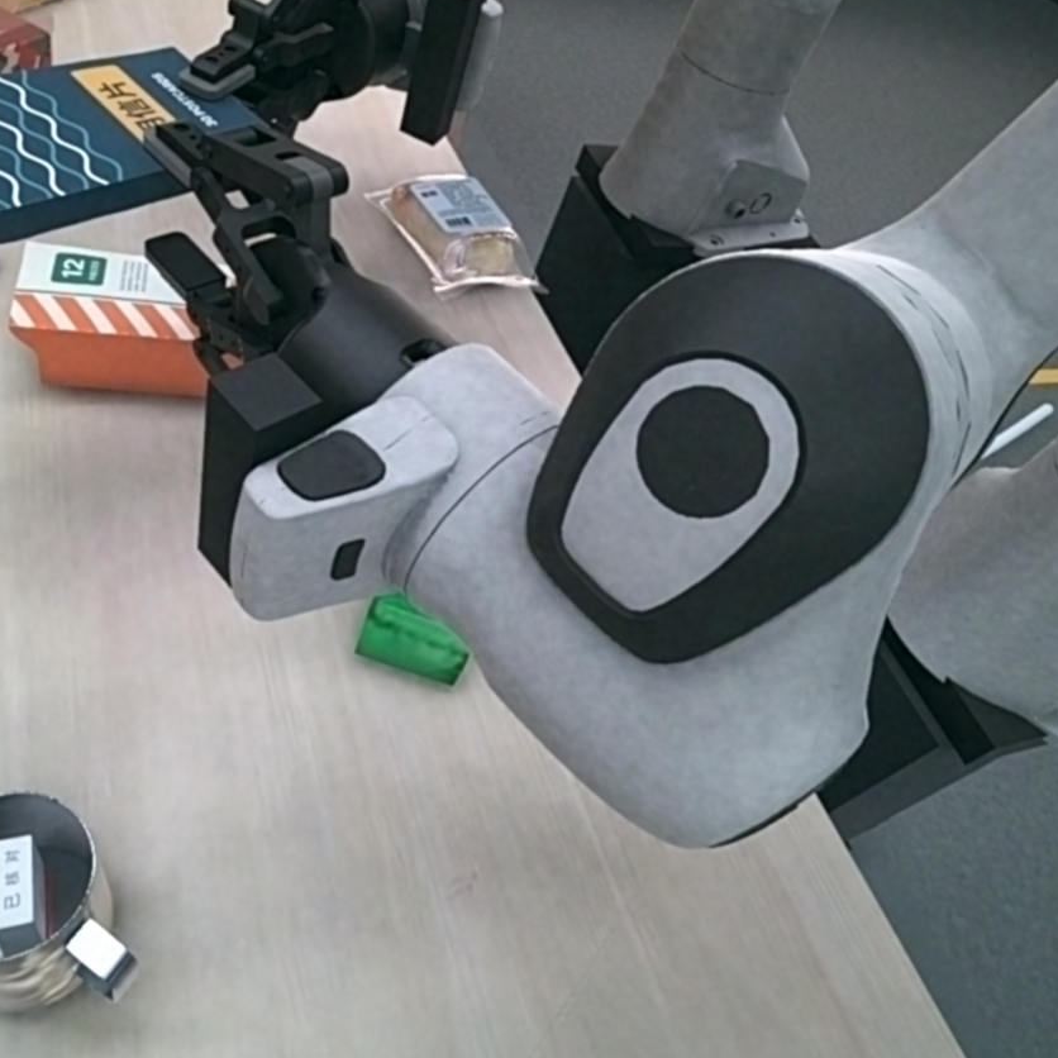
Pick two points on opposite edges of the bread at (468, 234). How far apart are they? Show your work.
Real size ≈ 8.0 cm
Edges: (426, 265), (501, 210)
Apparent size = sqrt((501 - 426)^2 + (265 - 210)^2) = 93 px
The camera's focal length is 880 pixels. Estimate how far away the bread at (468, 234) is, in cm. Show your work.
Distance from the camera = focal length * real size / apparent size = 880 * 8.0 / 93 = 75.7 cm
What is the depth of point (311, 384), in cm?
31.3
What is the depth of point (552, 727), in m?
0.274
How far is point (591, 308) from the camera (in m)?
0.910
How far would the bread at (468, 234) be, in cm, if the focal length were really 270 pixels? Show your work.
Distance from the camera = focal length * real size / apparent size = 270 * 8.0 / 93 = 23.2 cm
